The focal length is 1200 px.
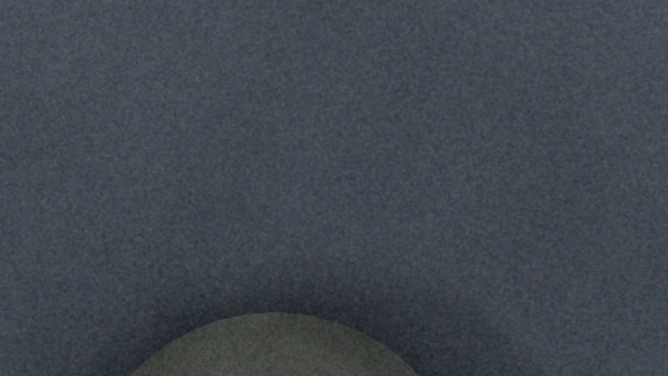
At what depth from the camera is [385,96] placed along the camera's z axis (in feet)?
0.464

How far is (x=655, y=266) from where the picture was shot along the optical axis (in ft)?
0.469

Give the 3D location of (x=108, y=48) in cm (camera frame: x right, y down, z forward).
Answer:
(-2.6, -1.6, 14.0)

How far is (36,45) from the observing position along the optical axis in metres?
0.140

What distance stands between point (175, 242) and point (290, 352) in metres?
0.034

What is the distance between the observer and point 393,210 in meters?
0.142

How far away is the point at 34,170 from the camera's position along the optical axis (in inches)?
5.49

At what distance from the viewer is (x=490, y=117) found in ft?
0.466

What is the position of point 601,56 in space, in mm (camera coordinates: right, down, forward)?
(31, -15, 143)

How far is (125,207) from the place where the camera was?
0.140 m

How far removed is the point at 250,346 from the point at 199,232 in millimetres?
32

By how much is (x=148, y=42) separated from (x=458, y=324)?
49mm

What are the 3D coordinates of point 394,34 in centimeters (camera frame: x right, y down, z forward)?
(0.7, -1.8, 14.2)

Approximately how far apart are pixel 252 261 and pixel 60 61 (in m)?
0.033

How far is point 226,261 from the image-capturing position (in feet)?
0.461

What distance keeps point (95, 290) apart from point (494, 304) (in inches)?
1.85

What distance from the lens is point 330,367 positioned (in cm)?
11.0
